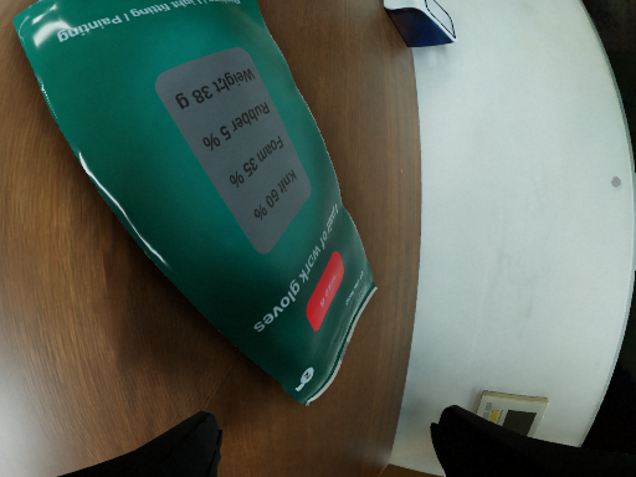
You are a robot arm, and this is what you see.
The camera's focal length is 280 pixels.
The distance between the lens and point [287, 170] is 14.5 cm.
For point [136, 157] versus point [363, 60], closer to the camera is point [136, 157].
Out of point [381, 439] and point [222, 257], closest to the camera is point [222, 257].
Point [399, 87] lies at roughly 34.0 cm from the camera.
Seen from the camera, point [66, 185] lies at a depth of 7.2 cm.
Point [287, 170] lies at a distance from point [136, 157] of about 8.0 cm.
